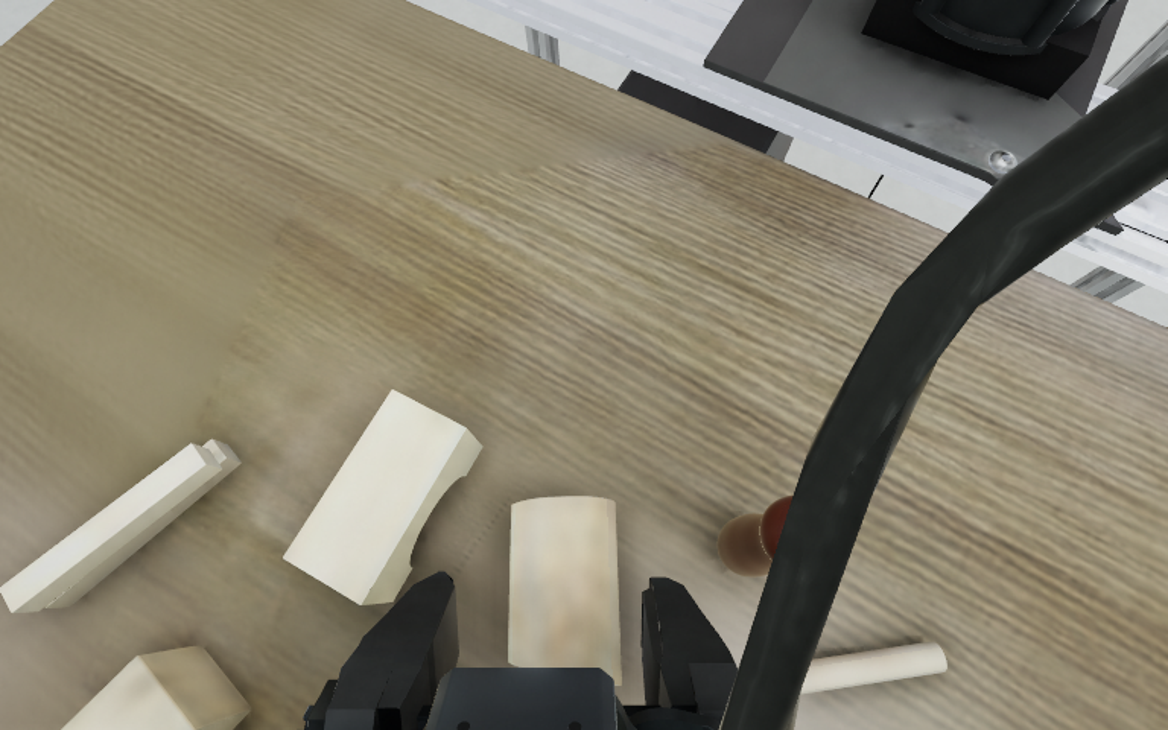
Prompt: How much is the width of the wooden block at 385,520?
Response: 0.031 m

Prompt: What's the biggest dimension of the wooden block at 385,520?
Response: 0.060 m

